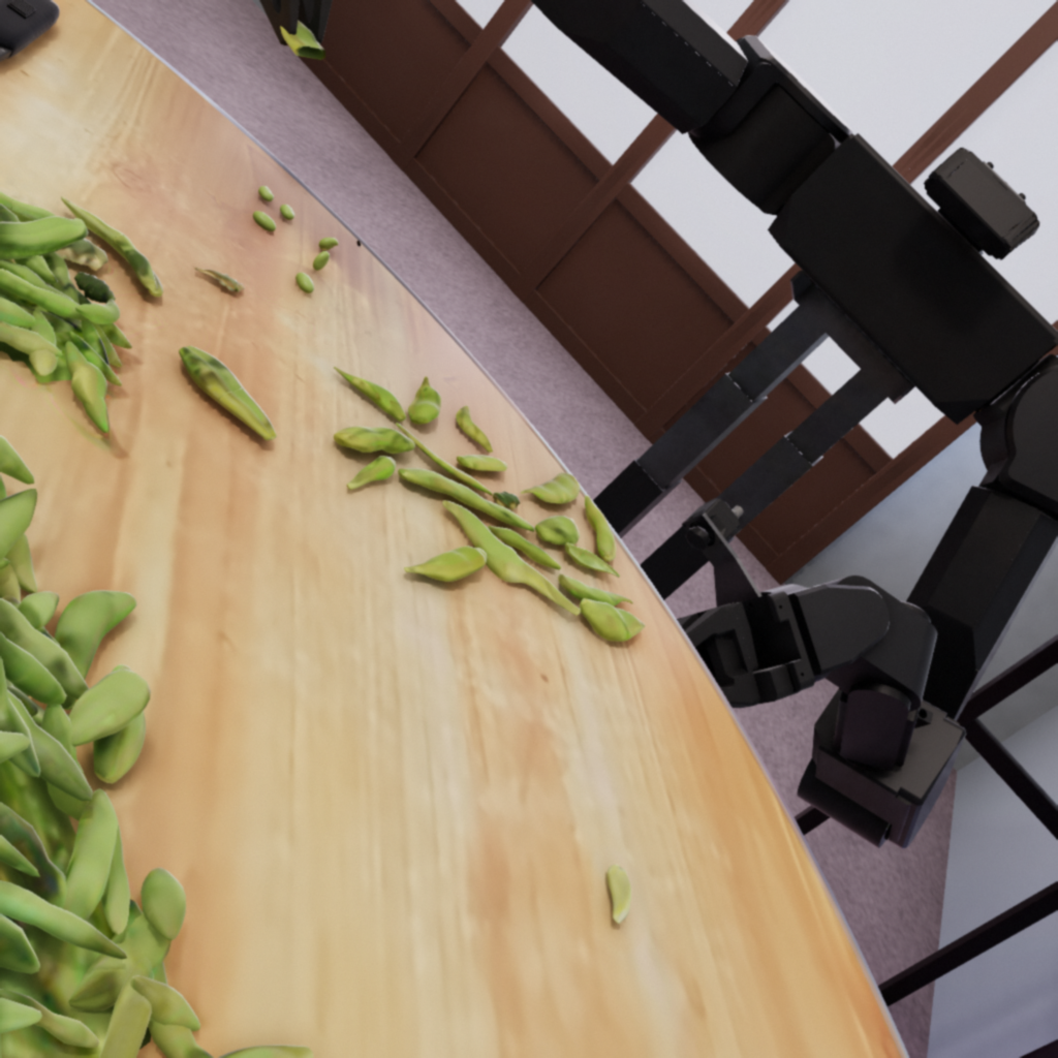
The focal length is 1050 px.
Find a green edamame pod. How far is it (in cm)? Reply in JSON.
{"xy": [215, 371], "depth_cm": 43.0}
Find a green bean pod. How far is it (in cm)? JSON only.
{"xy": [443, 562], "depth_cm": 45.3}
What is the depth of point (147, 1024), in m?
0.235
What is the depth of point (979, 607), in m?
0.938
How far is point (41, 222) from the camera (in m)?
0.392
